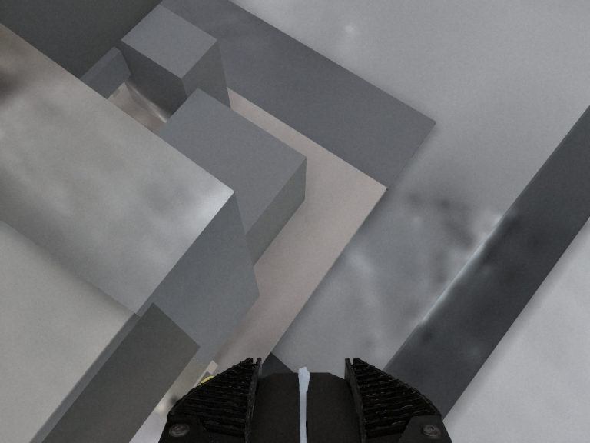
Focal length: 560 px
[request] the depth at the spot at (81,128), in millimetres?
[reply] 185 mm
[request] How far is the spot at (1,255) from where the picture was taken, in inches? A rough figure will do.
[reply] 7 in
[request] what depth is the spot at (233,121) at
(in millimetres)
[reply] 346 mm
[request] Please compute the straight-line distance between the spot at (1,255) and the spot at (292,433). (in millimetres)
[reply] 105 mm
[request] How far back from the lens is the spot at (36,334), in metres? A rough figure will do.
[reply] 0.17 m
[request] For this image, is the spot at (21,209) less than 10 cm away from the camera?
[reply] no
